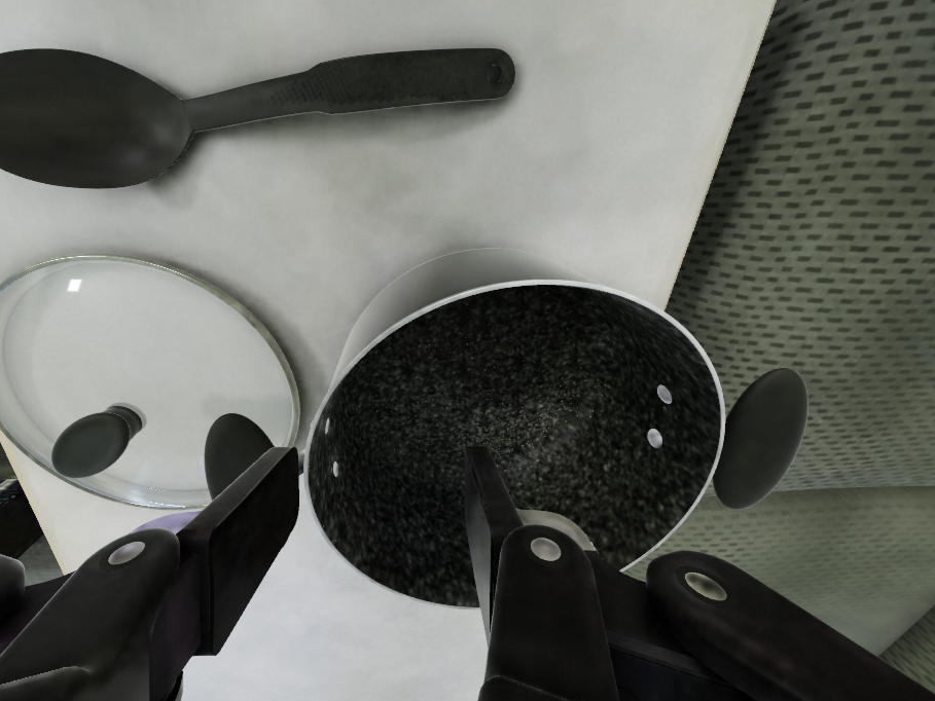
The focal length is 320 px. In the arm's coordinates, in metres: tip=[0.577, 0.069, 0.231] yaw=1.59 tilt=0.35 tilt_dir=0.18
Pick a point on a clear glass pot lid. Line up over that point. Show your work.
Clear glass pot lid: pixel (144, 364)
Spot straight below the gripper: (397, 302)
Gap right in the image ≈ -0.175 m
Gap up in the image ≈ -0.032 m
Image right, in the arm's axes = (cos(yaw), sin(yaw)) = (cos(1.59), sin(1.59)) = (-0.019, 1.000)
Image up, in the arm's axes = (-sin(yaw), cos(yaw)) = (-1.000, -0.019)
Move = gap right · image right + gap up · image up = -0.175 · (-0.019, 1.000) + (-0.032) · (-1.000, -0.019) = (0.035, -0.174) m
New position = tip + move = (0.577, 0.069) + (0.035, -0.174) = (0.612, -0.105) m
Distance to move = √(0.035² + (-0.174)²) = 0.177 m
Lined up to begin with (within 0.02 m)? 0.177 ≥ 0.02, so no
